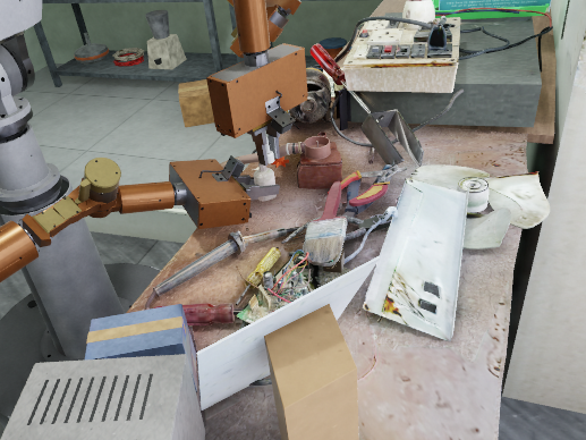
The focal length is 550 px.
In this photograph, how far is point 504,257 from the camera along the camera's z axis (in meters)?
0.77

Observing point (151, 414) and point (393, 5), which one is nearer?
point (151, 414)

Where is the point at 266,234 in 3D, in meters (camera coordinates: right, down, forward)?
(-0.040, 0.022, 0.836)

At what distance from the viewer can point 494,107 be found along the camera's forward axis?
103.0 centimetres

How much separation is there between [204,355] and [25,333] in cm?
114.7

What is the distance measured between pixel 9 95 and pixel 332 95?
0.67 m

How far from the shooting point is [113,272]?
154.9 cm

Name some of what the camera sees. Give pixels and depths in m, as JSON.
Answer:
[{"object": "thin flat panel", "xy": [229, 369], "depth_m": 0.510}, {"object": "grey metal bracket", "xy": [373, 128], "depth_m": 0.987}, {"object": "white metal plate", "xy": [414, 254], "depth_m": 0.753}]

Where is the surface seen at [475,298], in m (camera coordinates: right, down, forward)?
(0.234, 0.101, 0.714)

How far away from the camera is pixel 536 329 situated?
1.34 m

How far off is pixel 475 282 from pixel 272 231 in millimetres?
299

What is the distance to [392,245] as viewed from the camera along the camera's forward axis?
76.3 cm

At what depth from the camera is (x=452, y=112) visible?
1.06 meters

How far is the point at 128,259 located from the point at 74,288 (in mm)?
989

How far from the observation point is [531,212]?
837mm

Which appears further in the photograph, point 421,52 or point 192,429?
point 421,52

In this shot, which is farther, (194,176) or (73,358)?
(73,358)

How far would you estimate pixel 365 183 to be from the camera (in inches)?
37.82
